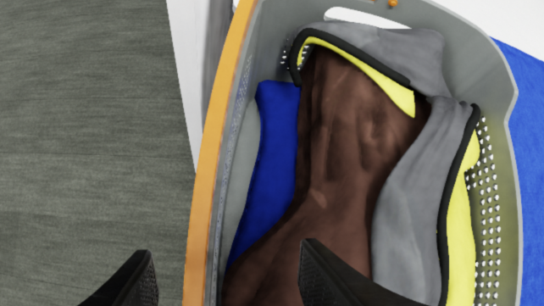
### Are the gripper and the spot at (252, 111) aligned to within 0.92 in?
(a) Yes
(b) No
(b) No

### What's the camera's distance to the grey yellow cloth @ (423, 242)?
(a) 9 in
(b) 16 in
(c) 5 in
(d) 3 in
(a) 9 in

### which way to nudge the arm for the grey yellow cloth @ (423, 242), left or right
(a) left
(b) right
(b) right

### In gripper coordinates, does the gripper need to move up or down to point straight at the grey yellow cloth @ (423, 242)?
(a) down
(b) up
(a) down

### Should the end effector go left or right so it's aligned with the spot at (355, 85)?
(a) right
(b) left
(a) right

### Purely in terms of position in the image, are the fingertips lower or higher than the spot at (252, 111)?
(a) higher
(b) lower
(b) lower

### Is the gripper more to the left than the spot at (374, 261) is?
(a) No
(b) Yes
(b) Yes

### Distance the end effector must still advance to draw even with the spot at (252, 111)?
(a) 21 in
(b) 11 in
(b) 11 in

